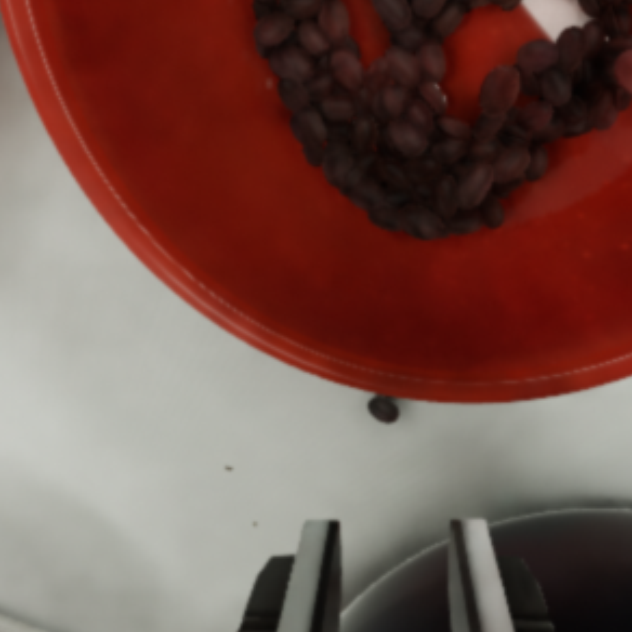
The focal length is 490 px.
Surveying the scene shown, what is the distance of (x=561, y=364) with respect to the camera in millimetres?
97

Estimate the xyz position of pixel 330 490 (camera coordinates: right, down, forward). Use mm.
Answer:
(11, 55, 192)

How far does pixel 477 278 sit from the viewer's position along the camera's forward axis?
118 millimetres

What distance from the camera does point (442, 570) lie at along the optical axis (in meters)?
0.17

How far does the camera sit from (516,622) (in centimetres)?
8.3

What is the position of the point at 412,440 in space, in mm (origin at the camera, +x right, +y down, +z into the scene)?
(38, 38, 177)

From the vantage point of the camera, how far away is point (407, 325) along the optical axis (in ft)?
0.36

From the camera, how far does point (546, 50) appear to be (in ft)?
0.32

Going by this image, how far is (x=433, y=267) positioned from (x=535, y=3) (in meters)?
0.07

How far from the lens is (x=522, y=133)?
0.11 m

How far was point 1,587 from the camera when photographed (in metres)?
0.23

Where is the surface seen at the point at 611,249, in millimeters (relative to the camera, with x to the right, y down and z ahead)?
(72, -17, 106)

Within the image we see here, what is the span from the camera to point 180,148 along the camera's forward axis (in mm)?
106

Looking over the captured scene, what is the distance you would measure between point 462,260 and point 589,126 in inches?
1.97
